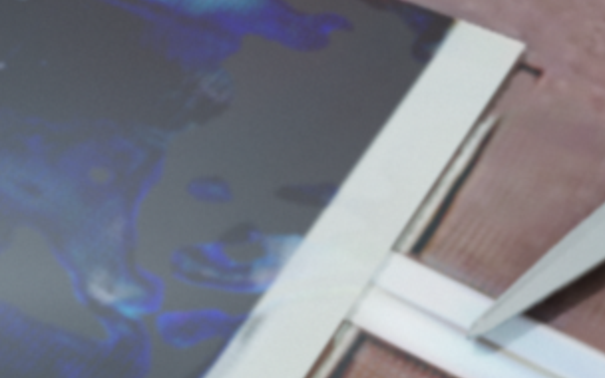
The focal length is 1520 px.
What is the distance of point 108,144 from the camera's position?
1.067 ft

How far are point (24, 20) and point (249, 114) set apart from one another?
0.060m

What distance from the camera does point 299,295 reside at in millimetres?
299

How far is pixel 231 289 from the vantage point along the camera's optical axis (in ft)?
0.986

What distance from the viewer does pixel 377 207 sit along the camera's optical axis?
1.027 ft

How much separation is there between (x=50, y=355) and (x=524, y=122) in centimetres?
11.4

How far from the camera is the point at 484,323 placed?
0.954 feet

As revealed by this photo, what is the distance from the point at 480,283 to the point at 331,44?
71 millimetres

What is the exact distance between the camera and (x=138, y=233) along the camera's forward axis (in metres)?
0.310

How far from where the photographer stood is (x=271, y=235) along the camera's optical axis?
309 millimetres

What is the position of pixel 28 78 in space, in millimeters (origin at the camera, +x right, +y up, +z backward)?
(-61, 24, -338)

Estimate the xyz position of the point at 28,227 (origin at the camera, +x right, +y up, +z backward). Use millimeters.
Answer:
(-56, -8, -311)

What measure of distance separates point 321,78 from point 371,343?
69mm

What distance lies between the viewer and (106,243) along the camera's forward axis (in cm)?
30.8

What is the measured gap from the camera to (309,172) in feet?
1.048

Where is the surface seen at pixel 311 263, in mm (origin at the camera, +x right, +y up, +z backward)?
(2, -15, -304)
